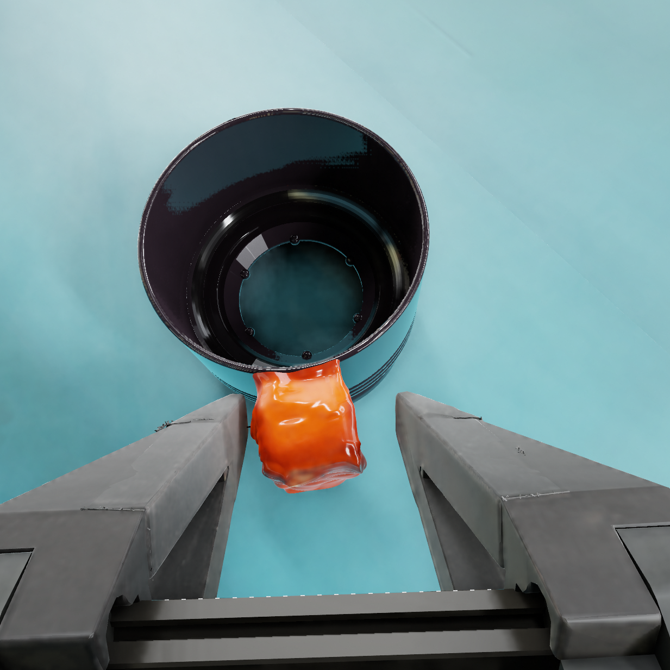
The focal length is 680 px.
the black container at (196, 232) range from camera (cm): 20.6
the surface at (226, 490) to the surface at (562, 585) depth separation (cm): 6.6
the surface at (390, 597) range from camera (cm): 9.0
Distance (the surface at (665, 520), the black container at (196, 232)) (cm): 15.5
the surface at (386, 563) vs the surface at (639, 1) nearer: surface at (386, 563)
